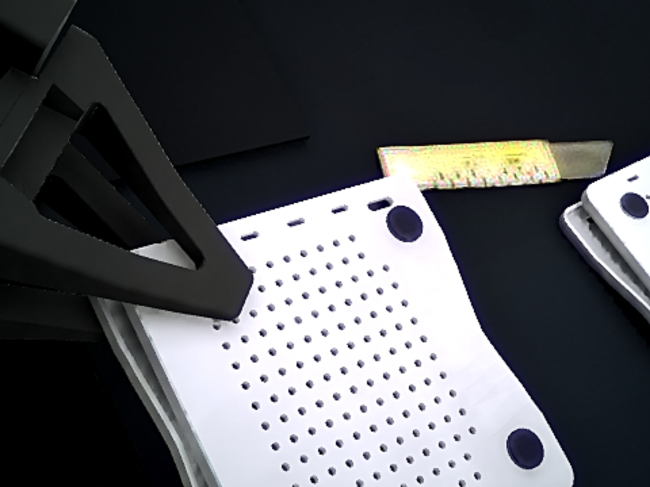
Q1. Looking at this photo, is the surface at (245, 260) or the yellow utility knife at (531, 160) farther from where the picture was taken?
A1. The yellow utility knife at (531, 160).

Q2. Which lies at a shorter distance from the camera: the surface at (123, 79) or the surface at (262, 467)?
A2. The surface at (262, 467).

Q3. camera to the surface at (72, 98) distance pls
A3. 0.301 metres.

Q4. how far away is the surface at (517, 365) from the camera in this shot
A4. 0.431 metres.

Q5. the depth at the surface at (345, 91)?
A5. 0.476 metres.

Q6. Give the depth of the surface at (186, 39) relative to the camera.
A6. 0.461 metres.

